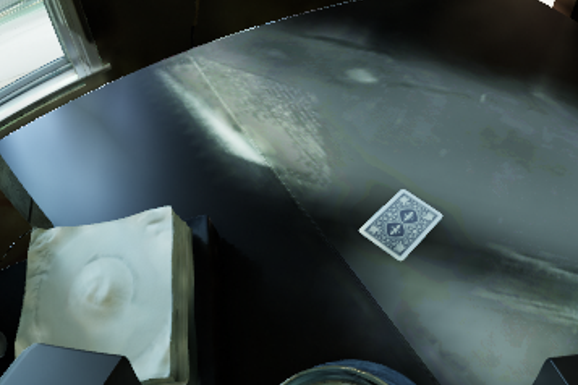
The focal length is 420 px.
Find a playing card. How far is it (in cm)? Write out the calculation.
Location: (399, 224)
Endpoints: (383, 207), (420, 240)
Size in pixels = sqrt((420 - 383)^2 + (240 - 207)^2) = 50 px
Physical size ≈ 6.2 cm
Distance from the camera = focal length * physical size / size in pixels = 420 * 6.2 / 50 = 52.1 cm
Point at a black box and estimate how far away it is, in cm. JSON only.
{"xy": [208, 332], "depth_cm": 36.8}
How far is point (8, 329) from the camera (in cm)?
38.3
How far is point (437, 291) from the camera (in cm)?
44.2
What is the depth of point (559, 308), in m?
0.432
